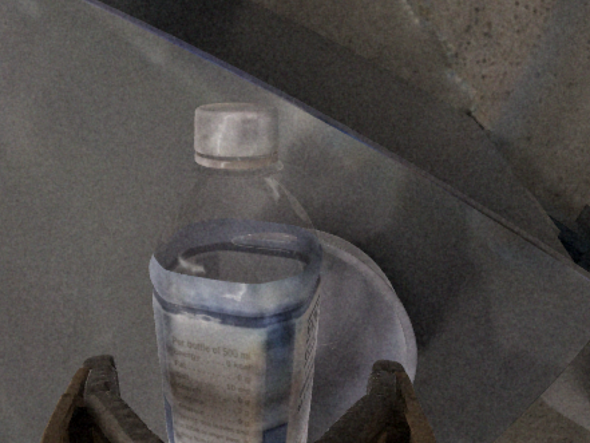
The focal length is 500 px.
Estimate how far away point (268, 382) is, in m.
0.170
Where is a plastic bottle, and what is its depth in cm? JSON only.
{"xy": [249, 323], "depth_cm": 16.3}
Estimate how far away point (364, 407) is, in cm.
13.0
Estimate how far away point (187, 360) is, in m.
0.175
